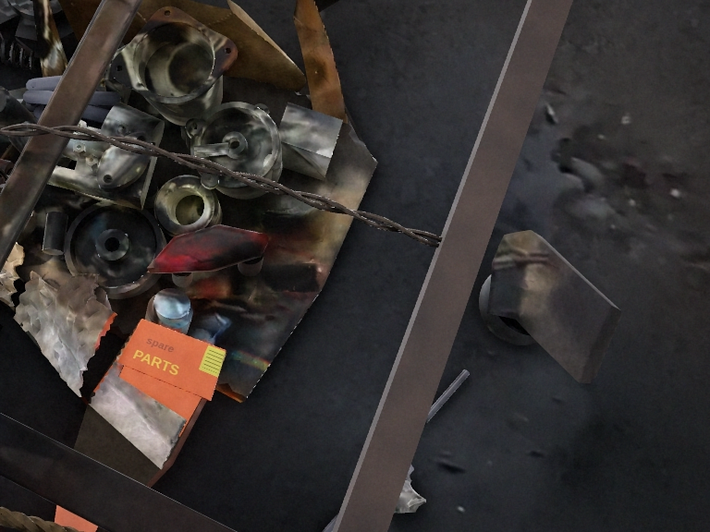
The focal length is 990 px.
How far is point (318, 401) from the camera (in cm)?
67.8
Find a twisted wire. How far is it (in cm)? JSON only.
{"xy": [341, 210], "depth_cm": 47.6}
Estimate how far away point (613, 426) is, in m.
0.704
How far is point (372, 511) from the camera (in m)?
0.441
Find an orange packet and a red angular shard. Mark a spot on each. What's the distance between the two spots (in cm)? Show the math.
Orange packet: pixel (138, 422), depth: about 61.0 cm
Red angular shard: pixel (207, 246), depth: about 64.6 cm
Gap in the image plane: about 11.6 cm
Depth gap = 64.6 - 61.0 = 3.6 cm
Straight-line distance = sqrt(gap in the image plane^2 + depth gap^2) = sqrt(11.6^2 + 3.6^2) = 12.1 cm
